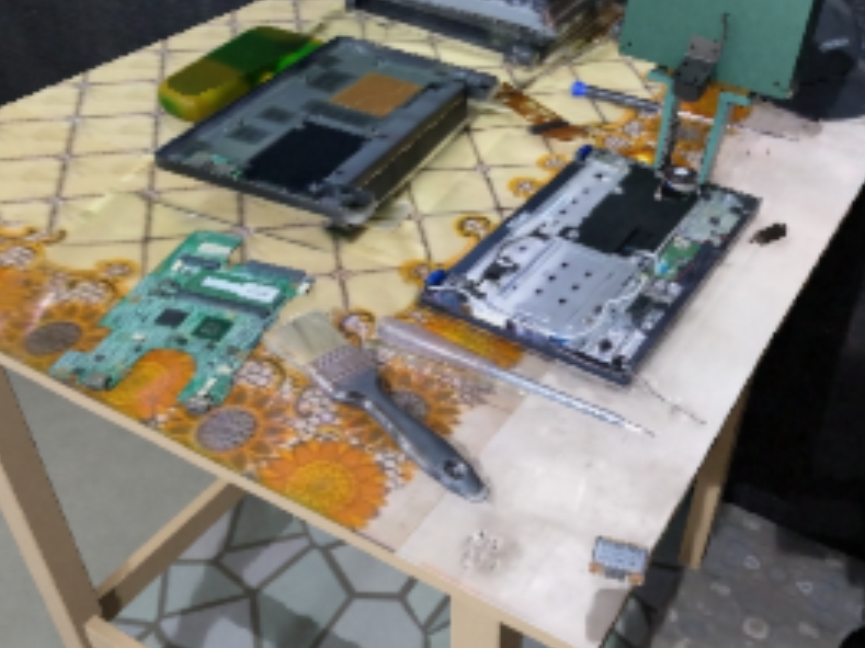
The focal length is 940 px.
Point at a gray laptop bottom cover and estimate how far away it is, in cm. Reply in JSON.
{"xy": [297, 120], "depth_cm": 83.2}
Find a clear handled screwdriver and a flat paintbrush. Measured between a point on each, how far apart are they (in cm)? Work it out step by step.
Clear handled screwdriver: pixel (399, 330), depth ≈ 64.0 cm
Flat paintbrush: pixel (343, 379), depth ≈ 61.0 cm
Difference across the image ≈ 4.4 cm
Depth difference = 64.0 - 61.0 = 3.0 cm
Straight-line distance = √(difference across the image² + depth difference²) = √(4.4² + 3.0²) = 5.3 cm
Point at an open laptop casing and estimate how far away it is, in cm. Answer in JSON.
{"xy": [550, 268], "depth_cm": 72.5}
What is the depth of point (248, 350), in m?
0.641
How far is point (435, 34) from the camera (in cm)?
107.1
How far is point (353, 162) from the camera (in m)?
0.762
